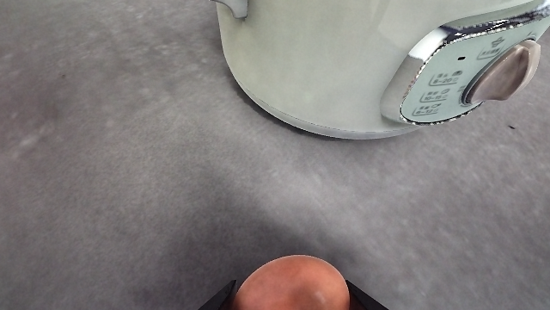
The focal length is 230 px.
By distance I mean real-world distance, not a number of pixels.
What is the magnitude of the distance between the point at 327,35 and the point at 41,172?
0.251 meters

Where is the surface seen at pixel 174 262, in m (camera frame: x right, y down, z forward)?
(-0.070, 0.075, 0.161)

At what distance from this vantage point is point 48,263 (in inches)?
6.31

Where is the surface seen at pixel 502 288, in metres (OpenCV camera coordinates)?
(0.152, 0.089, 0.154)

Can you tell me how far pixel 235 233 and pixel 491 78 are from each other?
18.5 cm

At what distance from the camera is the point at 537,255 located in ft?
0.538

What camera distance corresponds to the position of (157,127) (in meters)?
0.221

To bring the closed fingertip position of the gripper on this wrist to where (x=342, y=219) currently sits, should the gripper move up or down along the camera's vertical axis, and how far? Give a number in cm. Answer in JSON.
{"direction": "up", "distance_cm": 2.5}

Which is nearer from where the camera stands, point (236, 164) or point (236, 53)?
point (236, 53)

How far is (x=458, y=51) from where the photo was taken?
0.367 feet

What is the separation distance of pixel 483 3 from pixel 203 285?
0.215 m

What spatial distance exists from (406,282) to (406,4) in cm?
16.4

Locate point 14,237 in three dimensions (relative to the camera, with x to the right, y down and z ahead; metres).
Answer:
(-0.192, 0.060, 0.169)

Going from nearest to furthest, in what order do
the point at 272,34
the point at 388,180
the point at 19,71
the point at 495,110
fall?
the point at 272,34, the point at 388,180, the point at 495,110, the point at 19,71

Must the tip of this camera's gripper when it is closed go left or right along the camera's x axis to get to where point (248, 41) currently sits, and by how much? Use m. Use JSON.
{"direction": "left", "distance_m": 0.025}

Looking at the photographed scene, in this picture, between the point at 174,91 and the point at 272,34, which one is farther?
the point at 174,91

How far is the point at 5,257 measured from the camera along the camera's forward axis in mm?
162

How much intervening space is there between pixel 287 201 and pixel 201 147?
0.302 ft

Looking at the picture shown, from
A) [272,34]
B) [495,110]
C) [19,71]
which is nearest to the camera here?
[272,34]

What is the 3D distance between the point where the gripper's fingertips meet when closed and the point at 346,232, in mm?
68

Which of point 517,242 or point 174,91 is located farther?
point 174,91

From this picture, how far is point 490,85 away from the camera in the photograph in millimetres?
132

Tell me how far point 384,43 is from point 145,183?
196 millimetres

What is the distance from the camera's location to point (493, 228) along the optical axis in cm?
17.3

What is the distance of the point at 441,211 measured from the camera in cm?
18.0

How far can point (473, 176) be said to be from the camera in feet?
0.641

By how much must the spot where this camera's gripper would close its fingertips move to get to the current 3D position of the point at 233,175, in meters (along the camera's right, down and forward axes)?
(-0.043, -0.057, 0.070)
